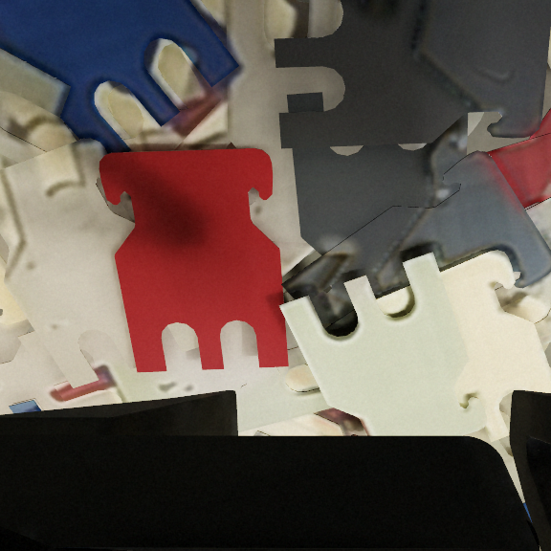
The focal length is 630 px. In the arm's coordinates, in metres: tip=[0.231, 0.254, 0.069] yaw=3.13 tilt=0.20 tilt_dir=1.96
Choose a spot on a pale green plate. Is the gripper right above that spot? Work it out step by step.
Pale green plate: at (414, 398)
Spot straight below the gripper: (353, 306)
Gap right in the picture ~ 0.023 m
Gap up in the picture ~ -0.040 m
Picture right, in the arm's axes = (cos(yaw), sin(yaw)) = (cos(3.13), sin(3.13)) = (-1.000, 0.012)
Picture up, in the arm's axes = (-sin(yaw), cos(yaw)) = (-0.012, -1.000)
Move = gap right * picture right + gap up * picture up = 0.023 * (-1.000, 0.012) + (-0.040) * (-0.012, -1.000) = (-0.023, 0.040) m
Target = tip + move = (0.231, 0.254) + (-0.023, 0.040) = (0.208, 0.294) m
Distance to move = sqrt((-0.023)**2 + 0.040**2) = 0.046 m
Lined up (within 0.02 m)? 0.046 >= 0.02, so no
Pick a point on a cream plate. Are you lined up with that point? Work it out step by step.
Cream plate: at (511, 353)
Spot straight below the gripper: (353, 306)
Gap right in the picture ~ 0.059 m
Gap up in the picture ~ -0.022 m
Picture right, in the arm's axes = (cos(yaw), sin(yaw)) = (cos(3.13), sin(3.13)) = (-1.000, 0.012)
Picture up, in the arm's axes = (-sin(yaw), cos(yaw)) = (-0.012, -1.000)
Move = gap right * picture right + gap up * picture up = 0.059 * (-1.000, 0.012) + (-0.022) * (-0.012, -1.000) = (-0.059, 0.023) m
Target = tip + move = (0.231, 0.254) + (-0.059, 0.023) = (0.172, 0.277) m
Distance to move = sqrt((-0.059)**2 + 0.023**2) = 0.063 m
Lined up (within 0.02 m)? 0.063 >= 0.02, so no
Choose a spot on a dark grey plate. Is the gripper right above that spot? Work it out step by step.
Dark grey plate: at (385, 176)
Spot straight below the gripper: (353, 306)
Gap right in the picture ~ 0.010 m
Gap up in the picture ~ 0.045 m
Picture right, in the arm's axes = (cos(yaw), sin(yaw)) = (cos(3.13), sin(3.13)) = (-1.000, 0.012)
Picture up, in the arm's axes = (-sin(yaw), cos(yaw)) = (-0.012, -1.000)
Move = gap right * picture right + gap up * picture up = 0.010 * (-1.000, 0.012) + 0.045 * (-0.012, -1.000) = (-0.011, -0.045) m
Target = tip + move = (0.231, 0.254) + (-0.011, -0.045) = (0.220, 0.209) m
Distance to move = sqrt((-0.011)**2 + (-0.045)**2) = 0.046 m
Lined up (within 0.02 m)? 0.046 >= 0.02, so no
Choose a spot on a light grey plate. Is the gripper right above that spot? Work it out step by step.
Light grey plate: at (77, 289)
Spot straight below the gripper: (353, 306)
Gap right in the picture ~ -0.094 m
Gap up in the picture ~ 0.005 m
Picture right, in the arm's axes = (cos(yaw), sin(yaw)) = (cos(3.13), sin(3.13)) = (-1.000, 0.012)
Picture up, in the arm's axes = (-sin(yaw), cos(yaw)) = (-0.012, -1.000)
Move = gap right * picture right + gap up * picture up = -0.094 * (-1.000, 0.012) + 0.005 * (-0.012, -1.000) = (0.094, -0.006) m
Target = tip + move = (0.231, 0.254) + (0.094, -0.006) = (0.325, 0.248) m
Distance to move = sqrt(0.094**2 + (-0.006)**2) = 0.094 m
Lined up (within 0.02 m)? 0.094 >= 0.02, so no
